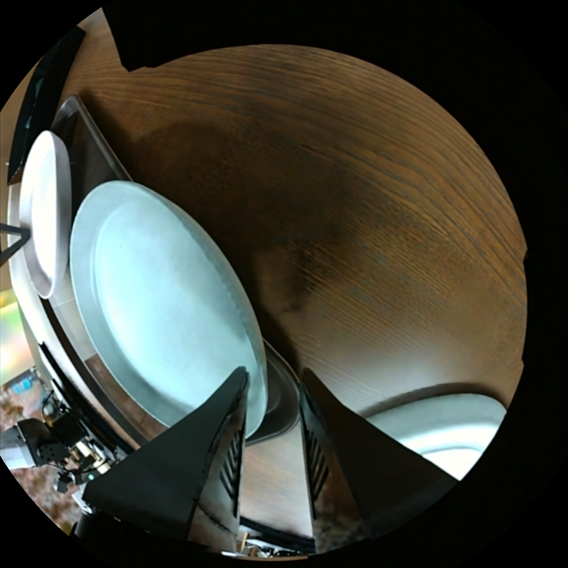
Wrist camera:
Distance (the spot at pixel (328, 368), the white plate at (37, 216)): 36.2cm.
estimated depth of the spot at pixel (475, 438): 8.7cm.
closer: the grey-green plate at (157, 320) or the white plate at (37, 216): The grey-green plate.
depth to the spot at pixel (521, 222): 0.9cm.
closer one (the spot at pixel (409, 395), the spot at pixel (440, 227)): The spot at pixel (440, 227).
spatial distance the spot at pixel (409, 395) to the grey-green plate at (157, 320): 16.6cm.
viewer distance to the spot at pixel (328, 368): 12.4cm.
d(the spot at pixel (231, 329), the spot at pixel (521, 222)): 11.2cm.
